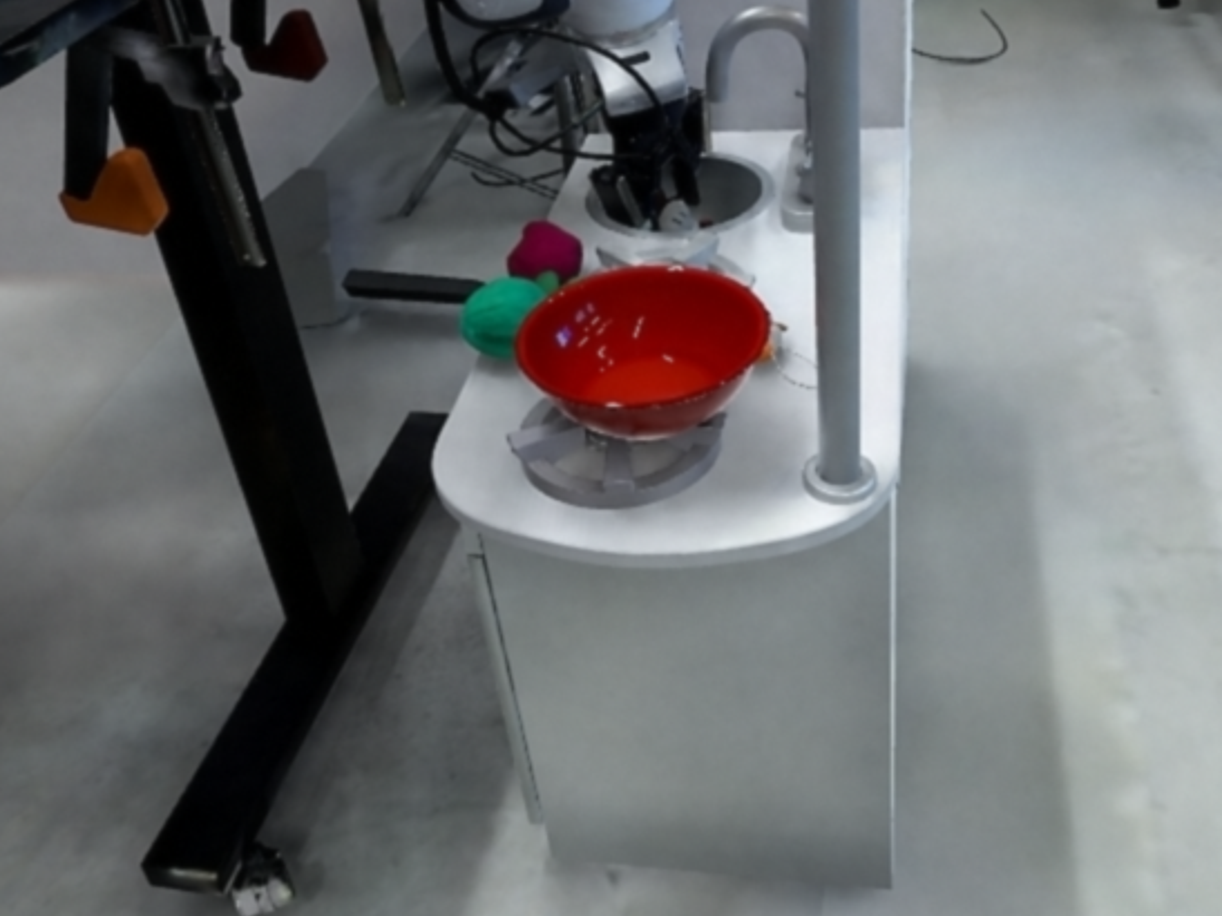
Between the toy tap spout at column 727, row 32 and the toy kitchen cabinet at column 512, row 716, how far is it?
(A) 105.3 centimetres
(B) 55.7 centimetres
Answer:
B
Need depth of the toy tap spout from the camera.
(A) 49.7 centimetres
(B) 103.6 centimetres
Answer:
B
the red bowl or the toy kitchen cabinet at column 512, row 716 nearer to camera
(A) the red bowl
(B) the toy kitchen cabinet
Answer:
A
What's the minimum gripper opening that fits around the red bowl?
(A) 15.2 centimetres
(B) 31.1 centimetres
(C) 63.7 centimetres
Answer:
A
